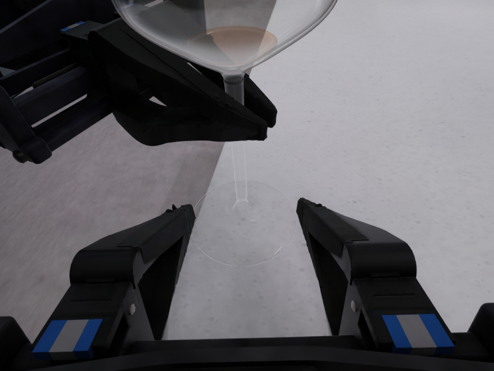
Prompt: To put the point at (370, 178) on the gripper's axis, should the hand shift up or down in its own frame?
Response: down

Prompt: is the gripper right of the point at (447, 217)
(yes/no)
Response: no

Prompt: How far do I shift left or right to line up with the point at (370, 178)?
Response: right: 10.4 centimetres

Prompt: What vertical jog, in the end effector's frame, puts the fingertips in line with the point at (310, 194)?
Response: down: 2.6 centimetres

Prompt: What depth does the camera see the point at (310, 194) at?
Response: approx. 23.5 centimetres

